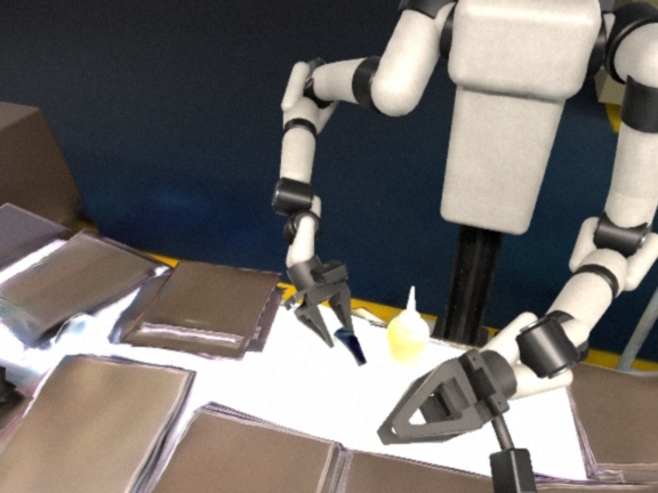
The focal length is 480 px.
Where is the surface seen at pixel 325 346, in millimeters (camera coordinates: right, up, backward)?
(-5, -165, -789)

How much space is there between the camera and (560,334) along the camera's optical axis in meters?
0.481

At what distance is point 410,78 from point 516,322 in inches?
16.16

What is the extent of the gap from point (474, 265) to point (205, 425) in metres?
0.693

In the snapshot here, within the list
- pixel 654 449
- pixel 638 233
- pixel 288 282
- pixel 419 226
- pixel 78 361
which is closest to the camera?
pixel 654 449

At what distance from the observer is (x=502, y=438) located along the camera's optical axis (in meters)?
0.463

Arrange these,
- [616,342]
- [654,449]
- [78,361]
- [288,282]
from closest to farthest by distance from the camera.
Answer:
[654,449], [78,361], [616,342], [288,282]

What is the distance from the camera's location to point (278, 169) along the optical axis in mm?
2654

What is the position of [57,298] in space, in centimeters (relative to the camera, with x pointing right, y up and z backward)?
(-47.7, -9.2, -89.0)

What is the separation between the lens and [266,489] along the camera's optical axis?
23.97 inches

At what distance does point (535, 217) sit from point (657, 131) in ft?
5.761

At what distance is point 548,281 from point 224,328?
153.8 cm

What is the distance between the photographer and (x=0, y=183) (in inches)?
59.60

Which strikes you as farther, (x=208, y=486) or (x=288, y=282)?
(x=288, y=282)

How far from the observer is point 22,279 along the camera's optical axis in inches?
36.70

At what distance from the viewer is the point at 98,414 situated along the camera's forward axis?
27.80 inches

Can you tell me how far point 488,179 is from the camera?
82.2 cm

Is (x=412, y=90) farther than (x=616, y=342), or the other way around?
(x=616, y=342)

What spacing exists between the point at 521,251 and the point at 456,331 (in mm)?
944

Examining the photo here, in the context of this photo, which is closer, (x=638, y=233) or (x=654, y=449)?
(x=654, y=449)

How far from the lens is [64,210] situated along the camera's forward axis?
1.746 m

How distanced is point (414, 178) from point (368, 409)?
1.976 meters

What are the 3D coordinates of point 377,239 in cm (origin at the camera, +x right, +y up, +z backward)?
(22.5, 3.4, -216.2)
